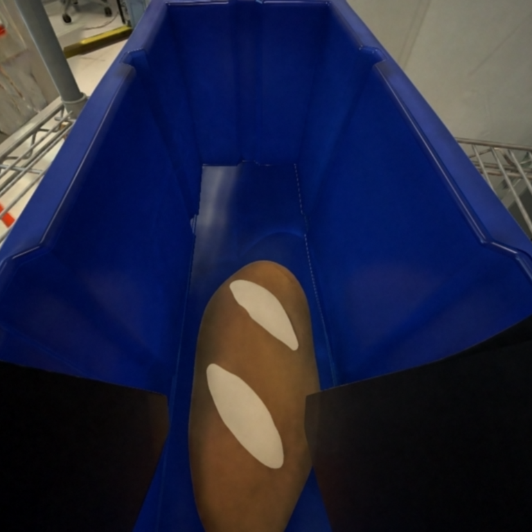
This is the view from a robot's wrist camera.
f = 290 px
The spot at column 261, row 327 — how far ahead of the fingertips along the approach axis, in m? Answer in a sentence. The approach-axis offset between the TCP and the spot at column 261, row 327 is 0.058 m.
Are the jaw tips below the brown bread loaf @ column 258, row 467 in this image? No.
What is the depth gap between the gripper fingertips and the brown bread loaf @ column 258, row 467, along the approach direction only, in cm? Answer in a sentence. Ignoring sideways offset, the brown bread loaf @ column 258, row 467 is ahead of the fingertips along the gripper's axis by 2.1 cm.
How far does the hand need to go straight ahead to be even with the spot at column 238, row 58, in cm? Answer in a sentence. The forward distance from the fingertips along the tool axis to the spot at column 238, row 58 is 19.0 cm.
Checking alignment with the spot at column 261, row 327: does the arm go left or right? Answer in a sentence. Compared with the jaws, the spot at column 261, row 327 is off to the right.
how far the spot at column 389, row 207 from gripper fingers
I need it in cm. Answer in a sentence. The gap between the jaw tips and the spot at column 389, row 207 is about 9.8 cm.
